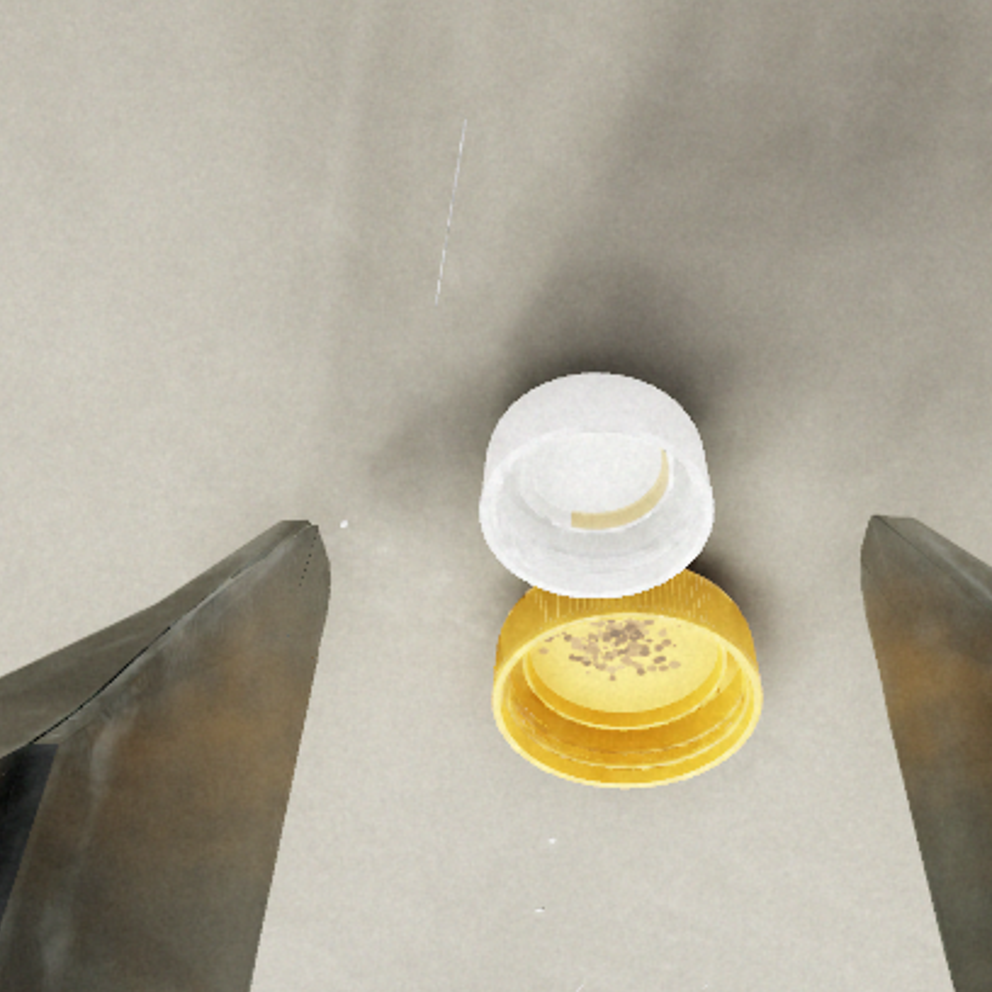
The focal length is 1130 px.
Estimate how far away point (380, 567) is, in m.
0.172
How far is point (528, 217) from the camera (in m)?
0.137
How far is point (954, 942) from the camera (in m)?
0.119
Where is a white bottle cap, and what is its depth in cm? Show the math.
Pixel: (635, 499)
Opposite edges: (483, 486), (709, 486)
Apparent size = 709 - 483 = 226 px
Real size ~ 2.9 cm
Depth = focal length * real size / apparent size = 1130 * 2.9 / 226 = 14.5 cm
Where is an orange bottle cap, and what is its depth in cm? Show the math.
Pixel: (638, 657)
Opposite edges: (491, 698), (758, 668)
Apparent size = sqrt((758 - 491)**2 + (698 - 668)**2) = 269 px
Real size ~ 4.0 cm
Depth = focal length * real size / apparent size = 1130 * 4.0 / 269 = 16.8 cm
